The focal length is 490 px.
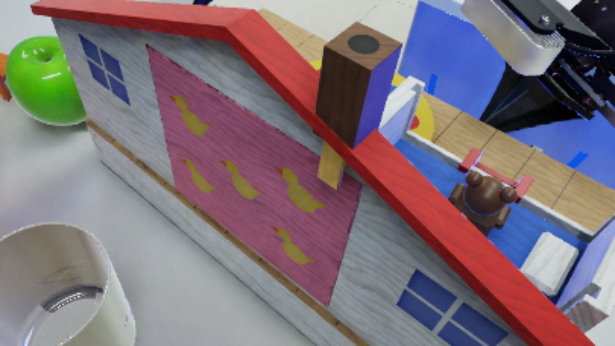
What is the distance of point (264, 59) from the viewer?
17.9 cm

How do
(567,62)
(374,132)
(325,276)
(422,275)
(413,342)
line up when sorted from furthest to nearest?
(567,62) > (325,276) > (413,342) > (422,275) > (374,132)

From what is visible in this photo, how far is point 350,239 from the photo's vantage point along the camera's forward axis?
0.225 metres

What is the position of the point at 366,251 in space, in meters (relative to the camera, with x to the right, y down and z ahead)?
(0.025, 0.035, 0.222)

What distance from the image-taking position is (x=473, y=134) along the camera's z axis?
392 millimetres

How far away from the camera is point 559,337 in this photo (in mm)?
177

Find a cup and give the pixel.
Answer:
(49, 327)

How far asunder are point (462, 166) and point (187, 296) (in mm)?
207

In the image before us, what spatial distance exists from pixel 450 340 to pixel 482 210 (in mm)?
60

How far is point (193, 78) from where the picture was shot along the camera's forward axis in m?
0.228

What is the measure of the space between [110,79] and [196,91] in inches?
3.74

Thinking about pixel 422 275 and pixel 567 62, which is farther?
pixel 567 62

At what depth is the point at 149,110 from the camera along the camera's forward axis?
284mm

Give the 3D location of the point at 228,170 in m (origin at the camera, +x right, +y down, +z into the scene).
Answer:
(-0.044, -0.001, 0.264)

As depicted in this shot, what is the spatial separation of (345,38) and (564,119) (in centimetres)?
30.9

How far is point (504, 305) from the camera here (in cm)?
17.4

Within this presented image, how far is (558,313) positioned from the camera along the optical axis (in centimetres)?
18.1

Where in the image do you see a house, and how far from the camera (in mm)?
(372,275), 232 mm
